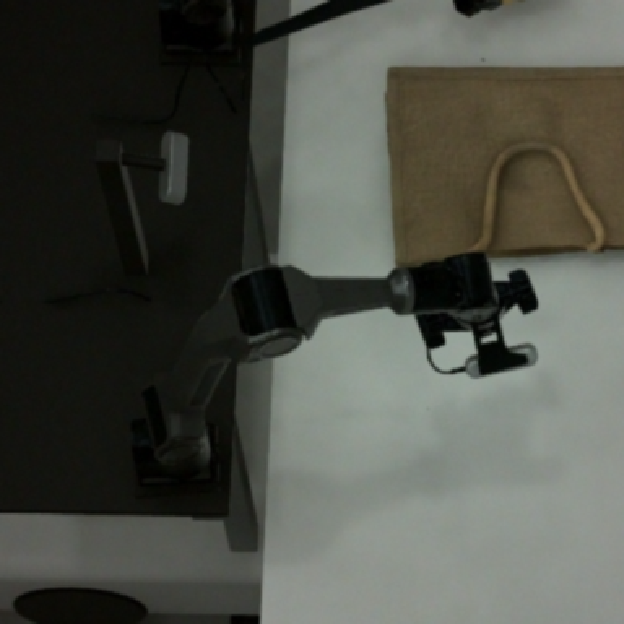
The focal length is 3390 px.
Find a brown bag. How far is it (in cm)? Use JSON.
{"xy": [554, 137], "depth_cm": 449.3}
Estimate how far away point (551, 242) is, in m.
4.445
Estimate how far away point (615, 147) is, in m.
4.484
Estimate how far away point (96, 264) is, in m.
4.382
